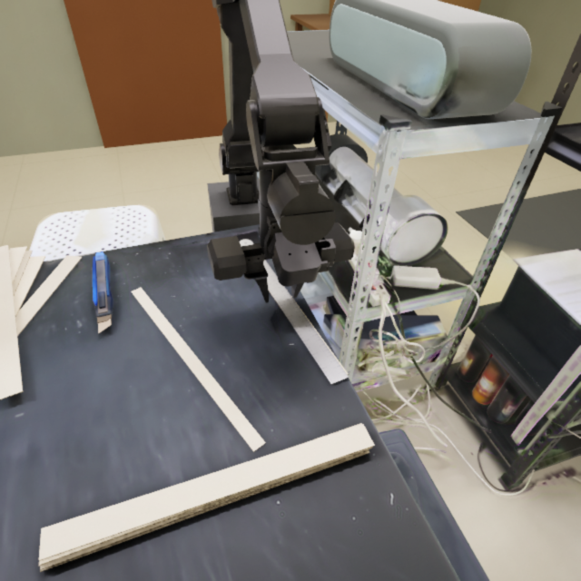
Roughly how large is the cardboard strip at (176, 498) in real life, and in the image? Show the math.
True size ≈ 32.4 cm
Opposite edges: (40, 544), (369, 434)
Size in pixels = √((369 − 40)² + (544 − 434)²) = 347 px
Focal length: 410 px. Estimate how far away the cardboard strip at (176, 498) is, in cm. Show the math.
Distance = focal length × true size / size in pixels = 410 × 32.4 / 347 = 38.3 cm
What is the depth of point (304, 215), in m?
0.40
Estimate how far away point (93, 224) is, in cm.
113.0
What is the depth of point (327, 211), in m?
0.41
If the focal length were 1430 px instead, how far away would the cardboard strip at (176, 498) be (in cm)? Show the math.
Distance = focal length × true size / size in pixels = 1430 × 32.4 / 347 = 133.5 cm
